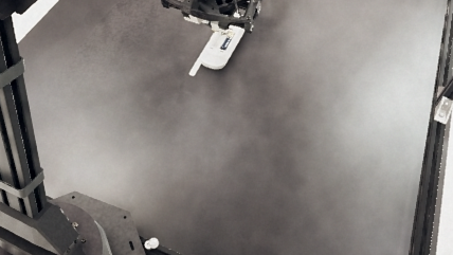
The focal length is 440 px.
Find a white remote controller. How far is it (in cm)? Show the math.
Position in the image: (209, 57)
Opposite edges: (210, 39), (231, 51)
Span in the image = √((231 - 210)² + (51 - 39)²) = 24 px
True span ≈ 4.6 cm
Distance = focal length · true span / span in the image = 440 · 4.6 / 24 = 84.3 cm
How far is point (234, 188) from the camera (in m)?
0.654
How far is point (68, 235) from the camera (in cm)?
41.6
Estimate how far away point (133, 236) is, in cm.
57.4
